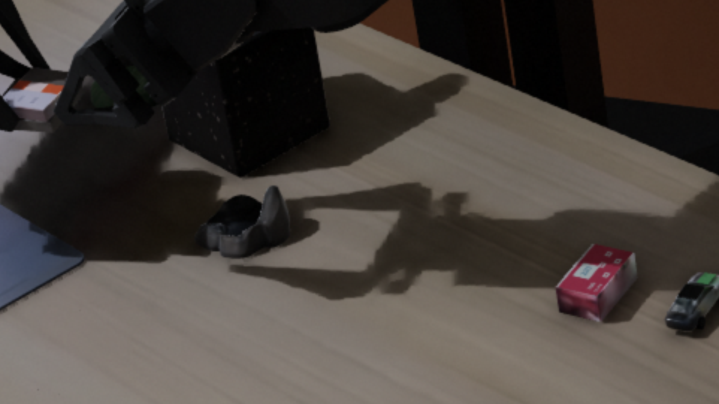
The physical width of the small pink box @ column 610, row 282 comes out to 4 centimeters.
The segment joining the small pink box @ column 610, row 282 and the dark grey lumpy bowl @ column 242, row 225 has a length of 30 centimeters.
